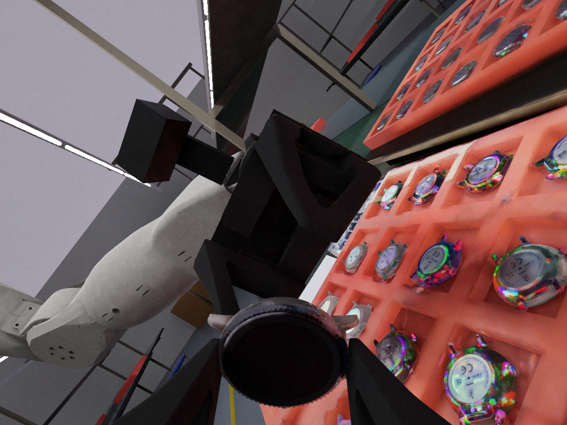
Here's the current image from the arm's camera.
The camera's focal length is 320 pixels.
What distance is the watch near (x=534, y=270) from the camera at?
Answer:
186 millimetres
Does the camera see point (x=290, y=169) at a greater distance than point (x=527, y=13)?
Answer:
no
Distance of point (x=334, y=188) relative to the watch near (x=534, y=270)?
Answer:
131 millimetres
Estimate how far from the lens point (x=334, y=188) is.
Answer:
166 millimetres
